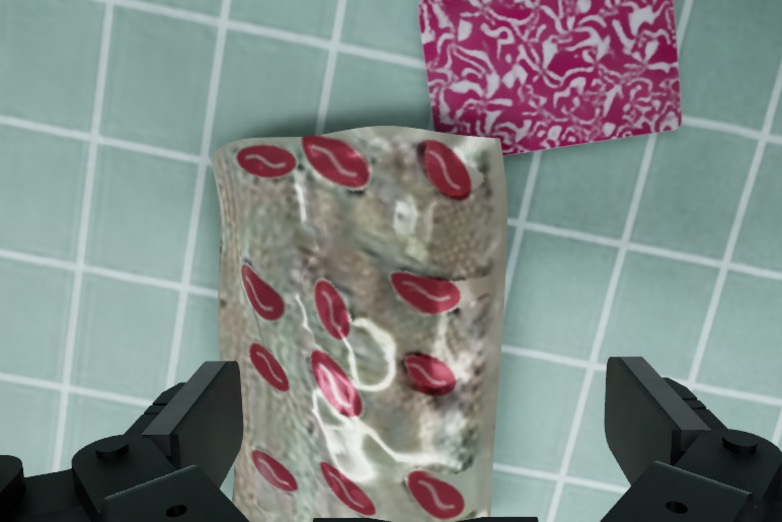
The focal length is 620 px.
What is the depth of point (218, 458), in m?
0.13
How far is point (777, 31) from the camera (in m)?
0.21
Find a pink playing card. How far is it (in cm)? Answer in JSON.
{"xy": [489, 49], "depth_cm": 21.4}
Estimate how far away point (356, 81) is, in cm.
21.8
